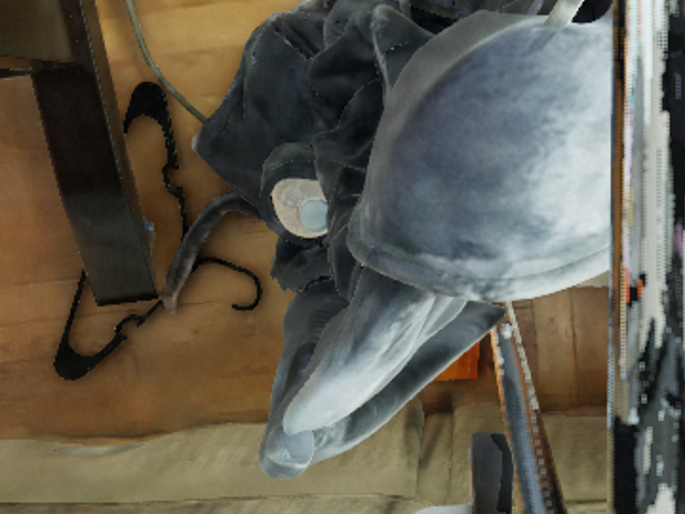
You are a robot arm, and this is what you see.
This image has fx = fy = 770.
**I want to know how far the hanger at 155,99 is from the camera.**
1.002 meters.

**Estimate how far from the lens pixel 581,96 is.**
0.198 meters.

**I'd like to know the distance between pixel 54,46 and the hanger at 155,99.**
0.198 meters.

**Need to know if pixel 162,54 is further from the camera than pixel 54,46. (yes/no)**
Yes.

**Find how much deeper pixel 195,174 is than pixel 96,499 in this image.**
0.177 meters.

**Estimate depth: pixel 573,417.**
0.983 meters.

**please estimate depth for pixel 278,345**
1.044 meters.

